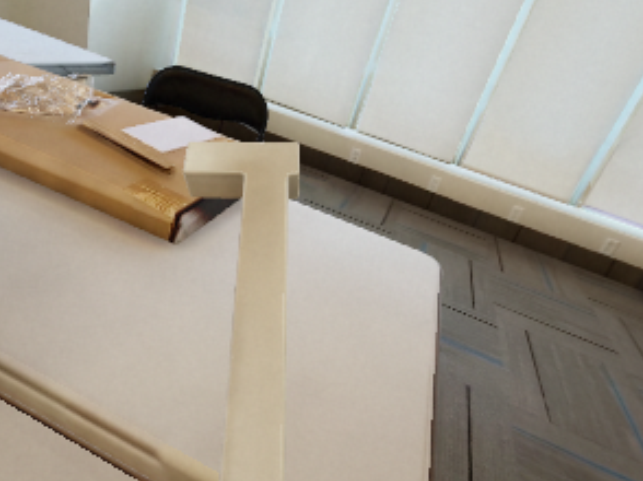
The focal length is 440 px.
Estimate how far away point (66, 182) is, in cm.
65.3
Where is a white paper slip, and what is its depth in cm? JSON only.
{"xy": [173, 141], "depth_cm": 79.2}
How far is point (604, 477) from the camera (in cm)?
146.1
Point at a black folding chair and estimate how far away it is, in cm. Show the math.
Location: (213, 101)
Opposite edges: (148, 81), (268, 117)
Size in the image = √((268 - 148)² + (117 - 81)²) = 125 px
Actual size ≈ 44.2 cm
Depth = focal length × actual size / size in the image = 440 × 44.2 / 125 = 155.6 cm
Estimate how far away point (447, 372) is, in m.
1.734
